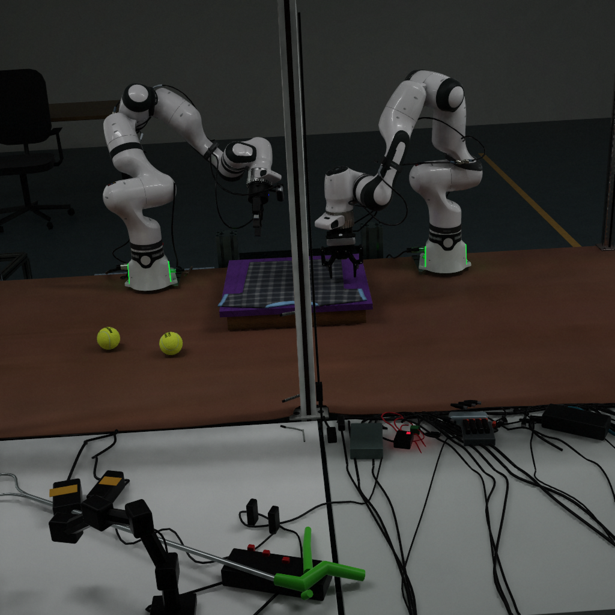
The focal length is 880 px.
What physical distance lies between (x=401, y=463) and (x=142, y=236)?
1.411 meters

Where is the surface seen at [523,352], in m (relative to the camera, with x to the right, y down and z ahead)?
(0.618, 0.128, 2.527)

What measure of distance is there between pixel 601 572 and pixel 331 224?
1.416m

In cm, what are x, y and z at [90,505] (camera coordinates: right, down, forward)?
(-38.2, 35.0, 155.5)

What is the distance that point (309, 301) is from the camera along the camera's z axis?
2.126 meters

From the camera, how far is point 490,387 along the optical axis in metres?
2.338

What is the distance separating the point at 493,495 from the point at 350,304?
38.15 inches

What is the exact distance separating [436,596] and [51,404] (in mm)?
1222

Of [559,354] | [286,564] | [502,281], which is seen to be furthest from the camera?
[502,281]

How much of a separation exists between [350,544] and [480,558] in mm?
255

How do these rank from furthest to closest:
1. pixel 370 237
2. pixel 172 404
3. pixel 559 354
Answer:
pixel 370 237, pixel 559 354, pixel 172 404

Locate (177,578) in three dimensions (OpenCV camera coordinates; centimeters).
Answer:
(-22.8, 47.5, 154.6)

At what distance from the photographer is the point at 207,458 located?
6.855 feet

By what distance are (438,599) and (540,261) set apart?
1.865 m

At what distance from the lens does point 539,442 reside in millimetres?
2085

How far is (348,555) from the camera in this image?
1.733 meters

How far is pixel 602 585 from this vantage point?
1617mm

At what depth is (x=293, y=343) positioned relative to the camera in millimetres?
2657

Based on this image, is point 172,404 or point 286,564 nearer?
point 286,564

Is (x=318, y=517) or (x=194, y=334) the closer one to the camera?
(x=318, y=517)

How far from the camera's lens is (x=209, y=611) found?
160.5 cm

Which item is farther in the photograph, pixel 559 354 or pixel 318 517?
pixel 559 354

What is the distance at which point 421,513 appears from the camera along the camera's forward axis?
6.031 ft
